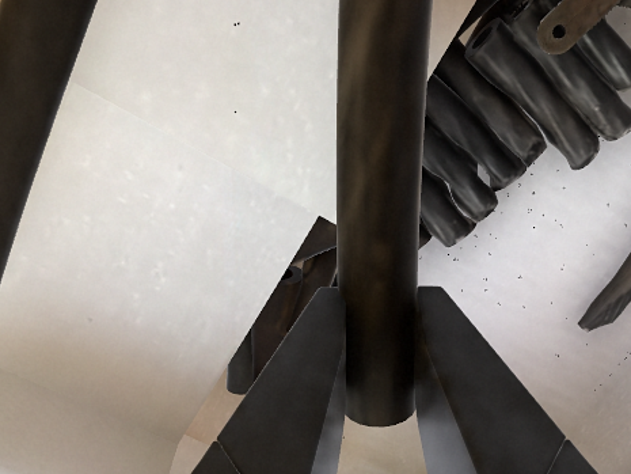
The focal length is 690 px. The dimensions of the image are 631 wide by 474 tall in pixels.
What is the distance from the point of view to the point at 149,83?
0.112m

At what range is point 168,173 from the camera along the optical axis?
14.6cm

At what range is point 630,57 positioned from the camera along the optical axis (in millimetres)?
206

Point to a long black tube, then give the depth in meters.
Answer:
(41,45), 0.099 meters

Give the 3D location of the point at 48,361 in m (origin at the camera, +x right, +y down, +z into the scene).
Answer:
(-0.061, 0.029, 0.163)

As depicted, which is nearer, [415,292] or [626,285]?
[415,292]

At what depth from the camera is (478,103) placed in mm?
214

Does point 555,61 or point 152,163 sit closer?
point 152,163

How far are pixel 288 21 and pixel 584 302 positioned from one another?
0.592 ft

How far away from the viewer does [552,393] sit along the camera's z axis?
0.260m

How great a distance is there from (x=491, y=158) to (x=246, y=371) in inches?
4.84

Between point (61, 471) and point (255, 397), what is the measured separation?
0.089 m

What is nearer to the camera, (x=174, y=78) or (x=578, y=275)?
(x=174, y=78)

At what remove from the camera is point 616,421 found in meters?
0.264

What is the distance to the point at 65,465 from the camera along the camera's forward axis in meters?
0.149

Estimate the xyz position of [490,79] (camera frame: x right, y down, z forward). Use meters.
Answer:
(0.054, -0.048, 0.211)

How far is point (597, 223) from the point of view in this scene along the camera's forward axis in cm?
23.5

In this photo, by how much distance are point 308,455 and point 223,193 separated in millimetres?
86
